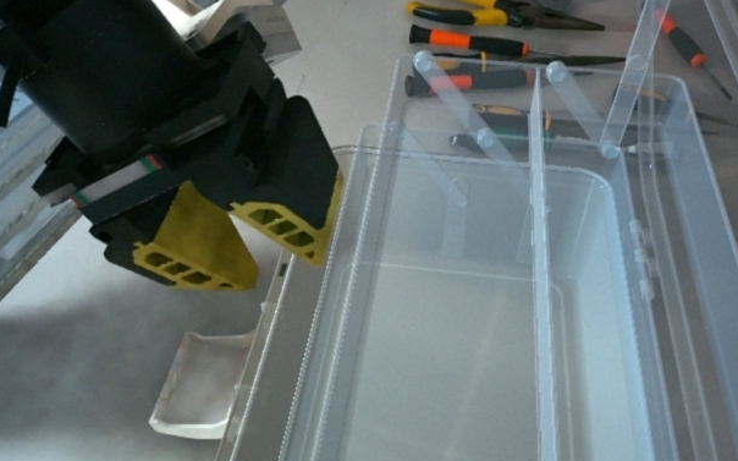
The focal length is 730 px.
**how far the spot at (175, 199) from the orange black screwdriver @ (483, 42)
(in inches) Digits only.**
13.8

**how far the spot at (20, 378) from the yellow handled pliers @ (511, 15)
(in inches) Digits only.**
18.2

**how far the spot at (122, 298) from the spot at (203, 434)
(in inches) Digits only.**
5.1

